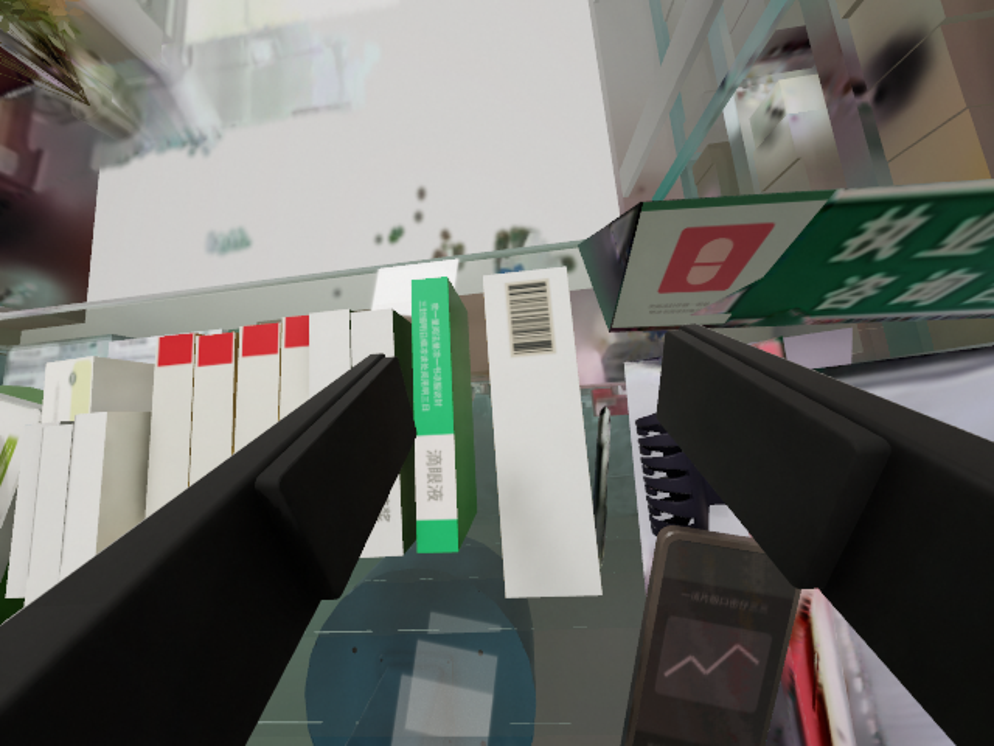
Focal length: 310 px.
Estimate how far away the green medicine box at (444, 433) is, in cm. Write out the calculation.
Actual span ≈ 14.7 cm
Edges: (441, 276), (447, 551)
Span in the image = √((447 − 441)² + (551 − 276)²) = 275 px
Depth = focal length × actual span / span in the image = 310 × 14.7 / 275 = 16.6 cm
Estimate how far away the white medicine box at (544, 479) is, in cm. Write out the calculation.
Actual span ≈ 13.1 cm
Edges: (530, 270), (553, 596)
Span in the image = √((553 − 530)² + (596 − 270)²) = 327 px
Depth = focal length × actual span / span in the image = 310 × 13.1 / 327 = 12.4 cm
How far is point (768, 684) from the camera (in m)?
0.168
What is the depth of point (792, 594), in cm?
16.2
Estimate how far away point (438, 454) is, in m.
0.163
